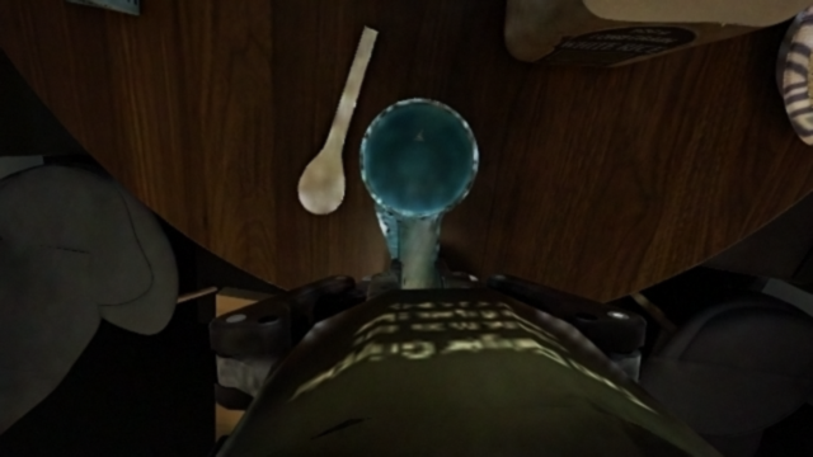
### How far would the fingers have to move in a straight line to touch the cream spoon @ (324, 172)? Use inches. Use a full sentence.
The straight-line distance between the gripper tips and the cream spoon is 5.1 inches.

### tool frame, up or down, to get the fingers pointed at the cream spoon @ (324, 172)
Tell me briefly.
The gripper should go up.

